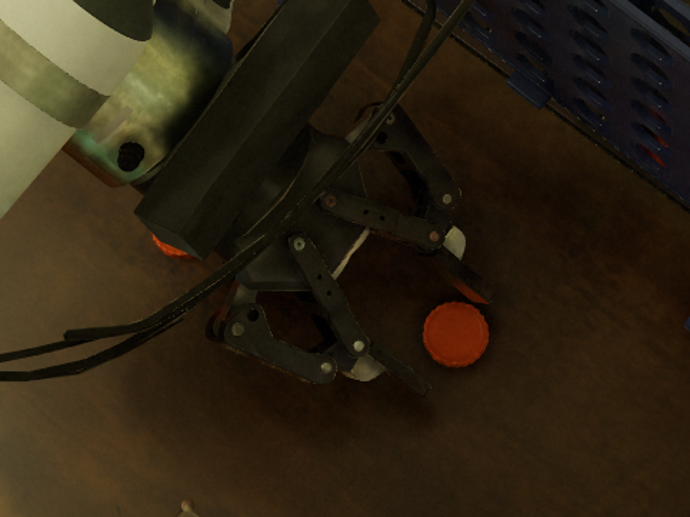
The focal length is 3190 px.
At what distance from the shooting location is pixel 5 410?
61.15 inches

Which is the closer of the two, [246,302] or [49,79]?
[49,79]

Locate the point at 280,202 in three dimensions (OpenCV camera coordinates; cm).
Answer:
(-3.0, -2.6, 147.1)

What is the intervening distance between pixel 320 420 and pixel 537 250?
13.4 cm

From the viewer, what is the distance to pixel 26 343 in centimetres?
156.1

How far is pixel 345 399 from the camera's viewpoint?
5.055 ft

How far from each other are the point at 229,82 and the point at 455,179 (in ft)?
0.666

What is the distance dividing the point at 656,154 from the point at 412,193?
0.122m

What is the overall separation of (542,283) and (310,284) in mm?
134

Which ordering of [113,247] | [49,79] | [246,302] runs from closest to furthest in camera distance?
[49,79], [246,302], [113,247]

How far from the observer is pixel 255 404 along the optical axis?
5.064ft

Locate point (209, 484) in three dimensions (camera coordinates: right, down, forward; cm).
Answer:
(-6.5, 10.9, 153.5)

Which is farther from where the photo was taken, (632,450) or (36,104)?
(632,450)

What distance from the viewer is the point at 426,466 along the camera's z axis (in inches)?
60.17

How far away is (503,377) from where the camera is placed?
1537 mm

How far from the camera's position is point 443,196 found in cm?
150.1

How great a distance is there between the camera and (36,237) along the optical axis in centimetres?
157.6
